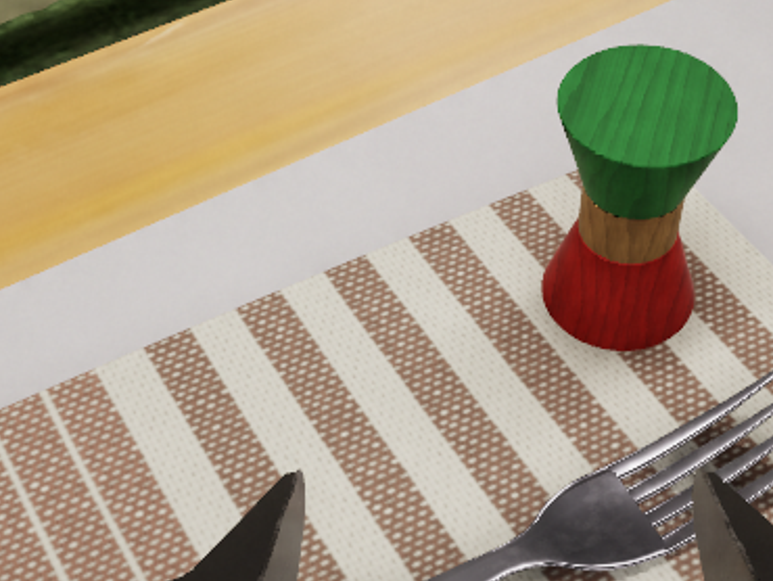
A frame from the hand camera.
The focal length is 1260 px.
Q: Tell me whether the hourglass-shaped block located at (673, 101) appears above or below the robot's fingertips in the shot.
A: Above.
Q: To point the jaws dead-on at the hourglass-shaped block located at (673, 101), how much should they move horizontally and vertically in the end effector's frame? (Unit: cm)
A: Right: 3.7 cm, then up: 1.4 cm.
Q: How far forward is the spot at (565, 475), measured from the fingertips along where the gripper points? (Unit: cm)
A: 9.9 cm.
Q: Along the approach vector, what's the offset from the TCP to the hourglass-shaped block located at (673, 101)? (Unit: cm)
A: 11.8 cm.
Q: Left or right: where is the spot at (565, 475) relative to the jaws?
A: Right.
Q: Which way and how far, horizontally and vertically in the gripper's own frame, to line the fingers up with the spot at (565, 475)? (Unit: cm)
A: Right: 1.7 cm, then down: 6.1 cm.
